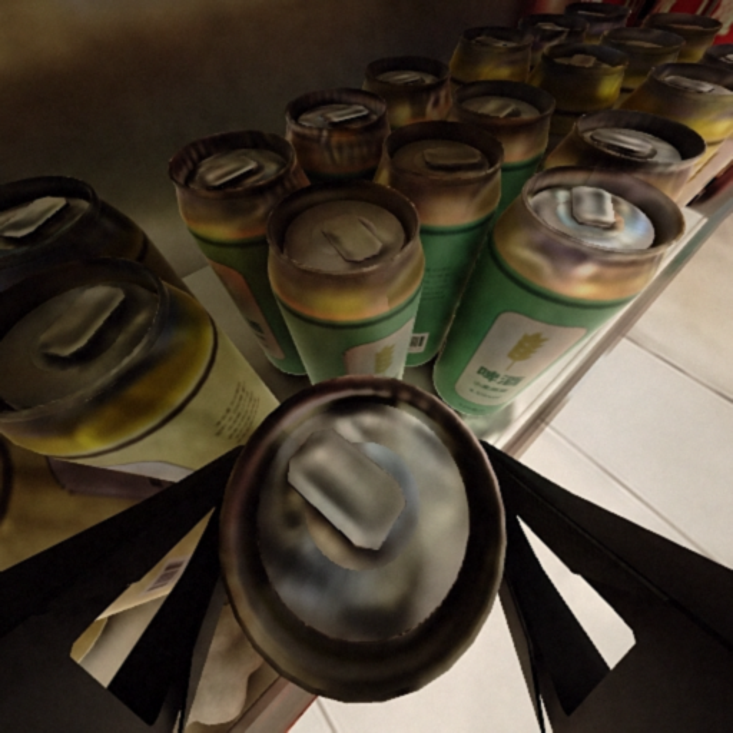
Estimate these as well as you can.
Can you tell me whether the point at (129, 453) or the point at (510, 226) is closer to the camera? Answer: the point at (129, 453)
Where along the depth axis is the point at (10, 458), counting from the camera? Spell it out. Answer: three inches
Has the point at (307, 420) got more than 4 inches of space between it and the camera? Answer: no
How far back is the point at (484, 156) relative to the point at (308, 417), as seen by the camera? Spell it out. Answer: two inches
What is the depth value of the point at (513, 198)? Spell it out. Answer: seven inches
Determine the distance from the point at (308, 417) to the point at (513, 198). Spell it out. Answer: seven inches
